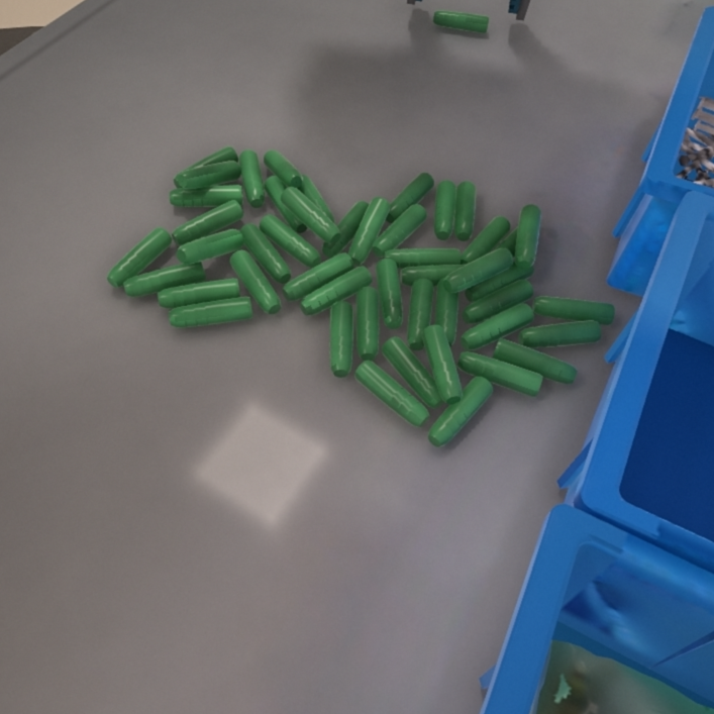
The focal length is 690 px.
How far away from the viewer does the spot at (212, 193) sit?
23.1 centimetres
Given the green plug at pixel (372, 307) and the green cylinder at pixel (456, 22), return the one closer to the camera.
the green plug
Depth of the spot at (214, 237) from the viewer?
21.4 centimetres
Which one's further back, the spot at (648, 466) or the spot at (698, 149)?
the spot at (698, 149)
Which has the lower depth value, the spot at (686, 608) or the spot at (688, 242)?
the spot at (686, 608)
How much distance separates the camera from the spot at (640, 361)?
14.9 centimetres
